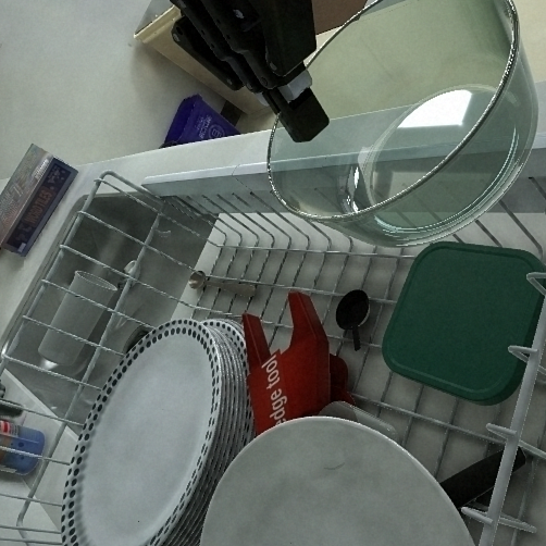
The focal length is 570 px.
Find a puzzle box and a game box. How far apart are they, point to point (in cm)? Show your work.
Puzzle box: at (35, 213), depth ≈ 149.0 cm
Game box: at (5, 208), depth ≈ 162.5 cm
Gap in the image plane ≈ 15.1 cm
Depth gap = 162.5 - 149.0 = 13.5 cm
Total distance = √(gap in the image plane² + depth gap²) = √(15.1² + 13.5²) = 20.3 cm
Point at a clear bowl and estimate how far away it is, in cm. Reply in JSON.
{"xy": [432, 76], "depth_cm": 35.3}
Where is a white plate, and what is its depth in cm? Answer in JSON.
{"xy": [129, 473], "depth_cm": 59.5}
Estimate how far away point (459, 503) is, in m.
0.389
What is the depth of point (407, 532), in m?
0.385
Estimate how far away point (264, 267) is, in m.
0.712
